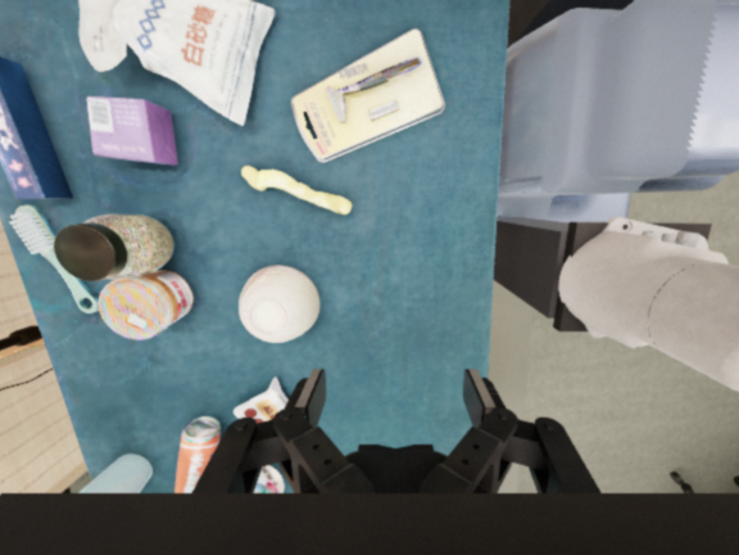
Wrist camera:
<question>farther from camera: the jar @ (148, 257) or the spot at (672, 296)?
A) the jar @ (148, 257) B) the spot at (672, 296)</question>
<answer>A)</answer>
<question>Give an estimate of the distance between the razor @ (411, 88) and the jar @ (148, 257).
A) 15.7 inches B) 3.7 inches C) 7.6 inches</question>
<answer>A)</answer>
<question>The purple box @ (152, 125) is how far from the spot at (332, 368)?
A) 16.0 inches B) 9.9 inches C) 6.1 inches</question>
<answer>A)</answer>
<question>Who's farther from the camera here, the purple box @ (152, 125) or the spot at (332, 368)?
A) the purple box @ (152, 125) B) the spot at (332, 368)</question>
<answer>B)</answer>
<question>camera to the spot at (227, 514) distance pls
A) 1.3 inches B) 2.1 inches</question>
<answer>A)</answer>
